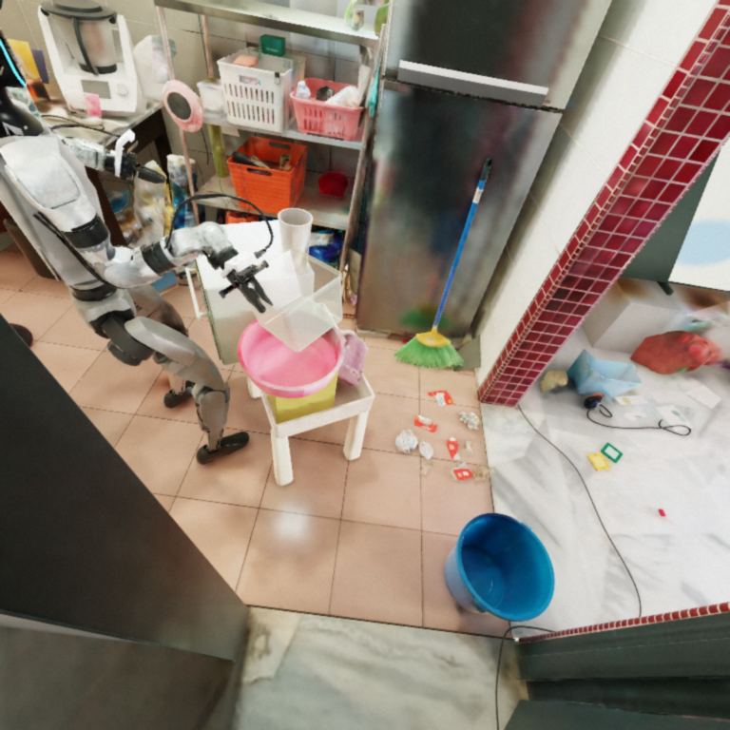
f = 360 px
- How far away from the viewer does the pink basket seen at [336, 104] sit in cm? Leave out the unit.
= 140
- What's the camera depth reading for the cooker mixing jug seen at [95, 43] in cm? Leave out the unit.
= 144
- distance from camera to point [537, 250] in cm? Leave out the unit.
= 138
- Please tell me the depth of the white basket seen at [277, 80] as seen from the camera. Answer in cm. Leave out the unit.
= 129
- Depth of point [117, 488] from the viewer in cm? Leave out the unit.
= 33
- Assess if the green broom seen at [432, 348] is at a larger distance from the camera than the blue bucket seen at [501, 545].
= yes
